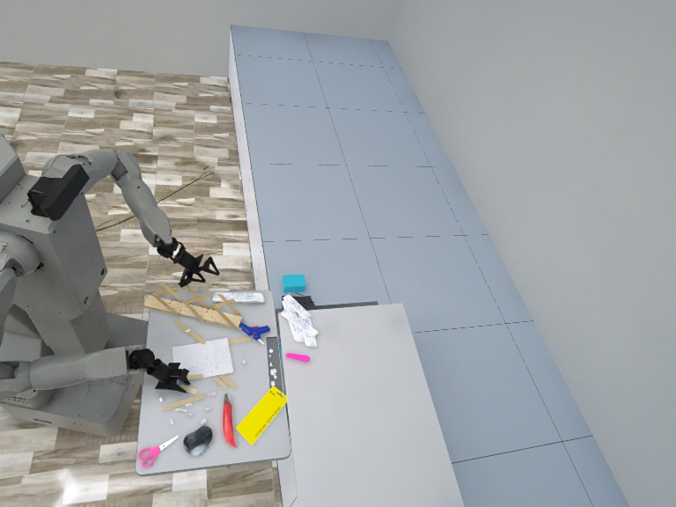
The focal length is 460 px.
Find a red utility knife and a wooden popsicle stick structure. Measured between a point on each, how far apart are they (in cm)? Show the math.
Red utility knife: at (226, 417), depth ≈ 164.0 cm
Wooden popsicle stick structure: at (165, 305), depth ≈ 181.4 cm
Difference across the image ≈ 47.4 cm
Depth difference = 181.4 − 164.0 = 17.4 cm
Straight-line distance = √(difference across the image² + depth difference²) = √(47.4² + 17.4²) = 50.5 cm
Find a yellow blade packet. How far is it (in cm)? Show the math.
Position in the image: (257, 417)
Edges: (243, 436), (282, 393)
Size in the image = √((282 − 243)² + (436 − 393)²) = 58 px
Actual size ≈ 20.7 cm
Depth = focal length × actual size / size in the image = 460 × 20.7 / 58 = 164.2 cm
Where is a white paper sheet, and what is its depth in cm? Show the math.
Position in the image: (218, 363)
Edges: (199, 342), (205, 377)
Size in the image = √((205 − 199)² + (377 − 342)²) = 36 px
Actual size ≈ 14.4 cm
Depth = focal length × actual size / size in the image = 460 × 14.4 / 36 = 184.0 cm
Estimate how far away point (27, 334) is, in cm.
181.5
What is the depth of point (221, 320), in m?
1.86
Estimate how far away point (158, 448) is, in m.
1.54
